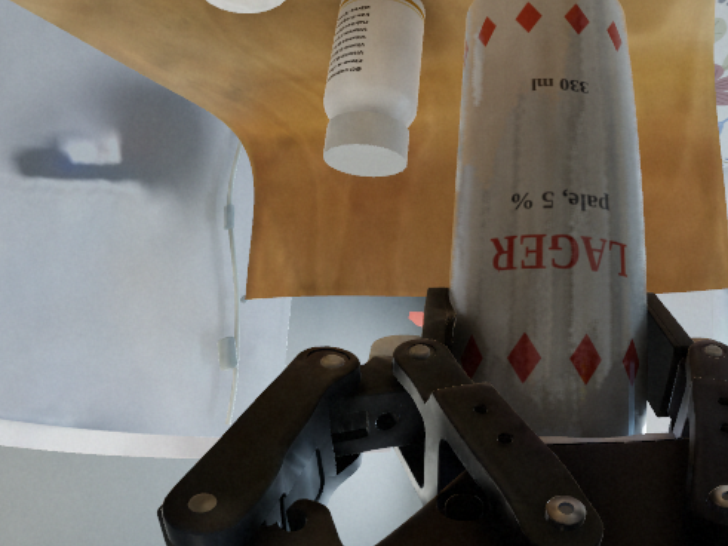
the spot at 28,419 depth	61.4 centimeters
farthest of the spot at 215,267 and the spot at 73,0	the spot at 215,267
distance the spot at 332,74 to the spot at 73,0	16.0 centimeters
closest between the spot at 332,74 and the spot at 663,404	the spot at 663,404
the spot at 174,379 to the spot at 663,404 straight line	72.7 centimeters
